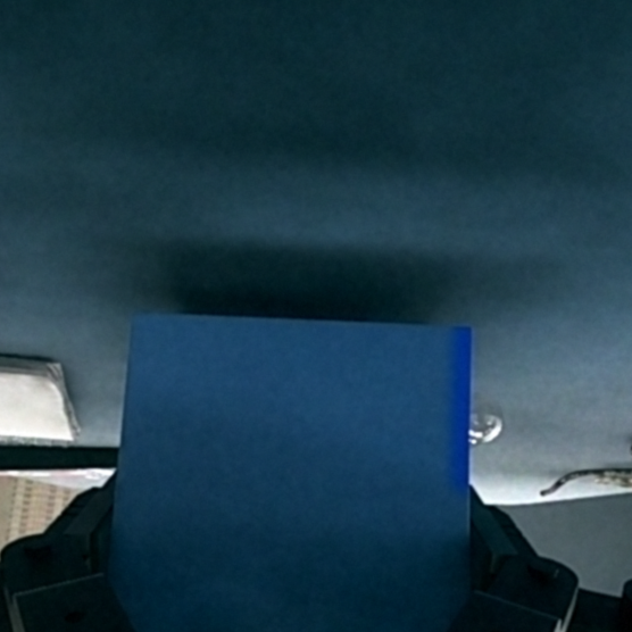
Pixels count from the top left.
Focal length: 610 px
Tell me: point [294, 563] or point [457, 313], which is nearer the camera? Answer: point [294, 563]
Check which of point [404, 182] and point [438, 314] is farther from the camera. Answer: I'd go with point [438, 314].
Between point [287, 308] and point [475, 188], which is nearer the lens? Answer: Closer: point [475, 188]
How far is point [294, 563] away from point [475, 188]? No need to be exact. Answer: It comes to 3 inches.
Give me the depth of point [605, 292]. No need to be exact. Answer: It's 5 inches away.
